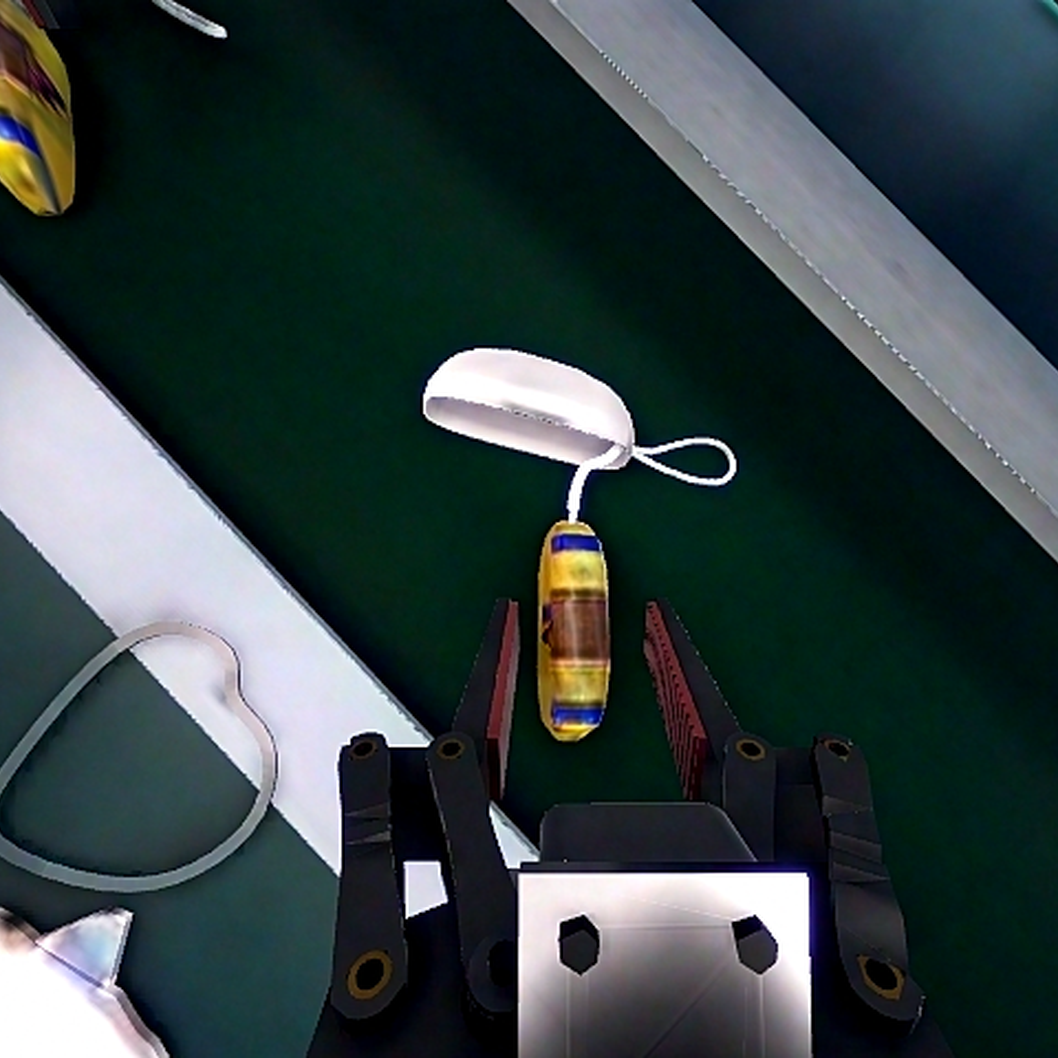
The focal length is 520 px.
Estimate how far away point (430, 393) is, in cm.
21.3
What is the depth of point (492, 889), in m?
0.086
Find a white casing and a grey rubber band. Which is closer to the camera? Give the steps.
White casing: pixel (571, 404), depth ≈ 21.9 cm
Grey rubber band: pixel (14, 856), depth ≈ 15.5 cm
Compare the depths: 15.5 < 21.9
Closer to the camera: grey rubber band
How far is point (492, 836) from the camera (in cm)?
9.5
